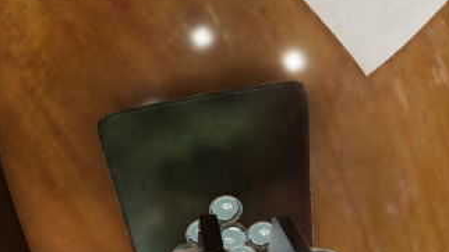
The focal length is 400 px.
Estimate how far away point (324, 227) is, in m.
0.24
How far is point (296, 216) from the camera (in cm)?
21.4
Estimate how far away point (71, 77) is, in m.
0.21
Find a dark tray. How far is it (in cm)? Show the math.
Pixel: (168, 153)
Opposite edges: (114, 188), (309, 162)
Apparent span = sqrt((309 - 114)^2 + (188 - 162)^2) = 197 px
Actual span ≈ 10.0 cm
Depth = focal length * actual span / apparent span = 400 * 10.0 / 197 = 20.3 cm
